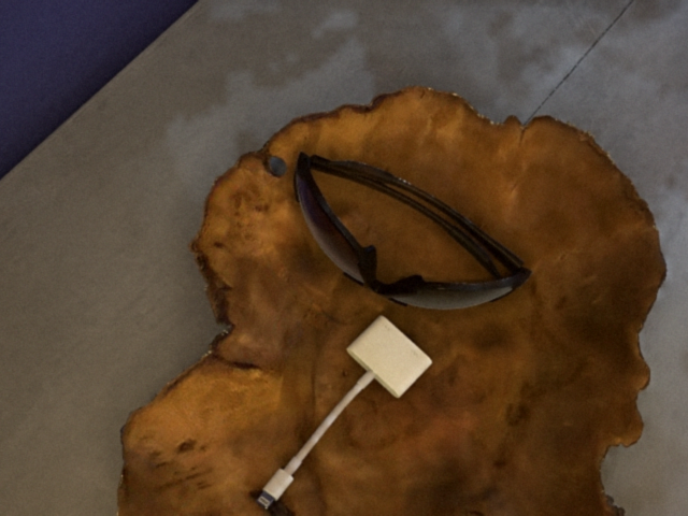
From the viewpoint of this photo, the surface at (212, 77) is 20.8 inches away.
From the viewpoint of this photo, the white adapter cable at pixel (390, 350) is 17.1 inches away.
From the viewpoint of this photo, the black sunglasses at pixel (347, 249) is 16.4 inches away.
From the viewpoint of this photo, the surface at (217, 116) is 20.4 inches away.
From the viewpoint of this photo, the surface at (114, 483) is 16.9 inches away.
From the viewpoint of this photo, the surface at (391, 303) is 17.8 inches away.
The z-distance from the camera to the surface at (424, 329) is 17.7 inches.
